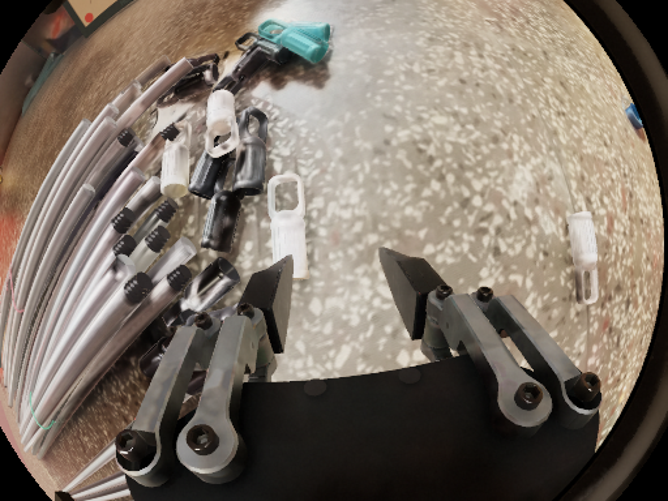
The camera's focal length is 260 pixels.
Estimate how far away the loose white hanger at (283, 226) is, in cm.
19.9
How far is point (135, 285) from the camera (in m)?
0.148
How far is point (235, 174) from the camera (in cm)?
19.9
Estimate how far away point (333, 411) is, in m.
0.041
